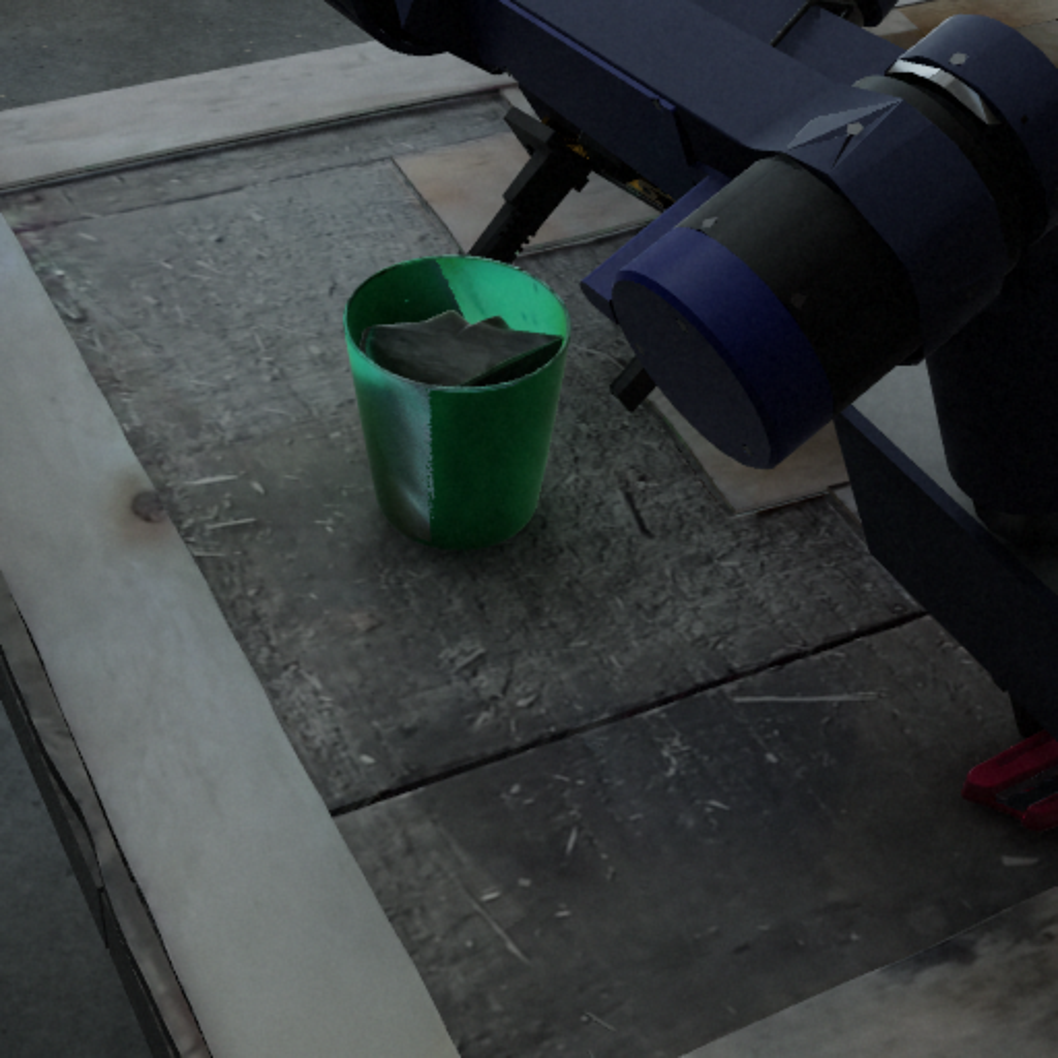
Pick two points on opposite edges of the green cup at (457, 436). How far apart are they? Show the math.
Real span ≈ 11.0 cm
Edges: (457, 254), (457, 549)
Apparent span = 549 − 254 = 295 px
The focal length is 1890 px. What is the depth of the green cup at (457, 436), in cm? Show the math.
Depth = focal length × real span / apparent span = 1890 × 11.0 / 295 = 70.5 cm
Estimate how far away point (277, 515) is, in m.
0.724
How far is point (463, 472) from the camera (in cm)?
67.9
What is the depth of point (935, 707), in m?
0.672
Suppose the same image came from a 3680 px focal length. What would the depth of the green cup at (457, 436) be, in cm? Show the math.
Depth = focal length × real span / apparent span = 3680 × 11.0 / 295 = 137.2 cm
